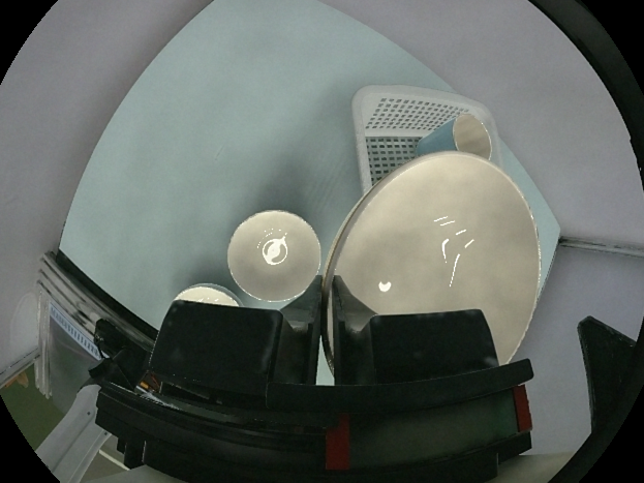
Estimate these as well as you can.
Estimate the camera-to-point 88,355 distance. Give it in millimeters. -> 308 mm.
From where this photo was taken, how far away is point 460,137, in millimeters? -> 340 mm.
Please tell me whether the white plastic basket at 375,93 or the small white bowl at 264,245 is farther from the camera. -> The small white bowl.
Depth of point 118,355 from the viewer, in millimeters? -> 280 mm.
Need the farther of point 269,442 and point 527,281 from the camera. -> Point 527,281.
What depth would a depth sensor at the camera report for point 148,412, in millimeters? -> 27 mm.
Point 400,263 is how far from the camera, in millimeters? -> 203 mm.
